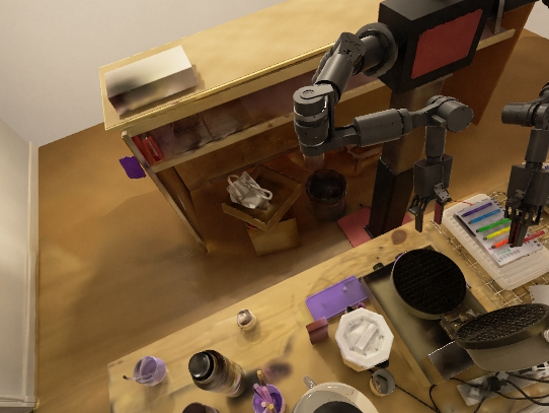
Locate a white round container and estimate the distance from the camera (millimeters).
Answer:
[305, 411], 587 millimeters

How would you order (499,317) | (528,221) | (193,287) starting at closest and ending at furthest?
(499,317) < (528,221) < (193,287)

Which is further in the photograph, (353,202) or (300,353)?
(353,202)

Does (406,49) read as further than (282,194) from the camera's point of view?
No

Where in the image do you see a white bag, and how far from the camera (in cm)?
[245,191], 183.0 cm

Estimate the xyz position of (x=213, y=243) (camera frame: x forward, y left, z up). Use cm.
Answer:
(243.5, 47.4, -28.0)

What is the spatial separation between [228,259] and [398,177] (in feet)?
4.354

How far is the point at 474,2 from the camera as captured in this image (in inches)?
38.83

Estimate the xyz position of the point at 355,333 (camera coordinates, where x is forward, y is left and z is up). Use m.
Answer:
(0.815, -0.205, -0.322)

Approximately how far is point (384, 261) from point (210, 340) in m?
0.657

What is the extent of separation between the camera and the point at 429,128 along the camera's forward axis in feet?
2.588

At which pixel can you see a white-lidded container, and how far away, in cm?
(372,338), 80.3 cm

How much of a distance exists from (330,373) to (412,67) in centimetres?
103.0

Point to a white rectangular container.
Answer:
(505,277)

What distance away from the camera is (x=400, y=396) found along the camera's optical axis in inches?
35.31

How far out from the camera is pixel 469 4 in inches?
38.76

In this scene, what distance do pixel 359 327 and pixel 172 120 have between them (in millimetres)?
1268

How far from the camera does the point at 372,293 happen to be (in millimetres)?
975

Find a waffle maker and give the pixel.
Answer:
[438,324]

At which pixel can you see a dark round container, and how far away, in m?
(323,200), 2.173 m

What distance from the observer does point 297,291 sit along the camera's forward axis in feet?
3.641

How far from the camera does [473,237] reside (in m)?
1.045

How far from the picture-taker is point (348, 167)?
104.27 inches
